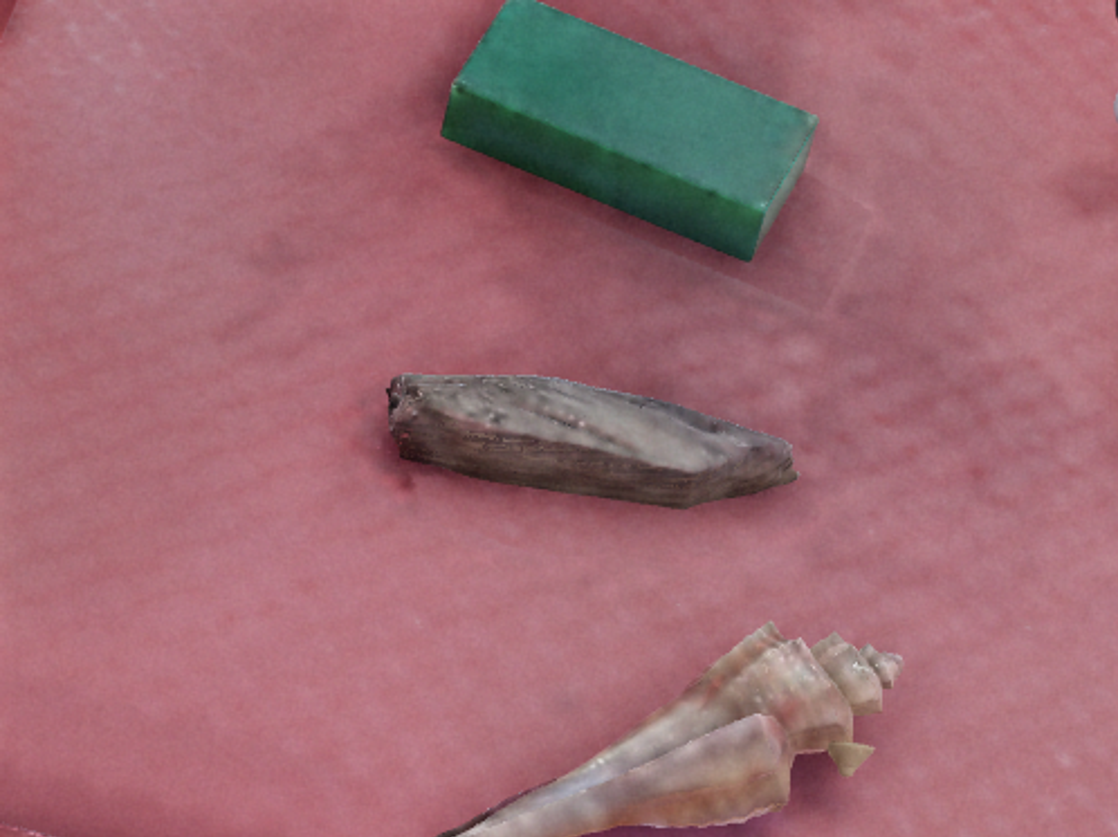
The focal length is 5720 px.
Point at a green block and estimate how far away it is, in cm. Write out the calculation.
Pixel: (618, 149)
Edge pixels: (467, 60), (790, 192)
Apparent size = √((790 - 467)² + (192 - 60)²) = 349 px
Real size ≈ 6.3 cm
Depth = focal length · real size / apparent size = 5720 · 6.3 / 349 = 103.3 cm
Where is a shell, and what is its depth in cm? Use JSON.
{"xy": [739, 721], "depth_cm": 92.0}
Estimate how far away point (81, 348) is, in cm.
99.0
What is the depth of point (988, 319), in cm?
103.5
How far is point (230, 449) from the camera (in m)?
0.98
